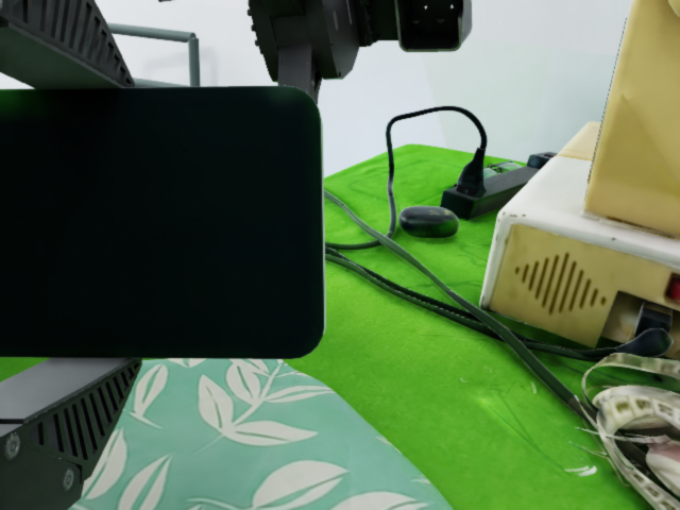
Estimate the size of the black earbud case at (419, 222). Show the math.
Physical size ~ 5.6 cm
Opposite edges: (398, 222), (458, 222)
Size in the image = 458 - 398 = 60 px
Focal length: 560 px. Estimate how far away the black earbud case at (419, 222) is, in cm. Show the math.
Distance from the camera = focal length * physical size / size in the image = 560 * 5.6 / 60 = 52.3 cm
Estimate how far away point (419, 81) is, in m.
1.003
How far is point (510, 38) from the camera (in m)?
0.880
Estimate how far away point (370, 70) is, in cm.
106.2
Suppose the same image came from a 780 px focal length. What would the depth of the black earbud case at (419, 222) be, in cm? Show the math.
Distance from the camera = focal length * physical size / size in the image = 780 * 5.6 / 60 = 72.8 cm
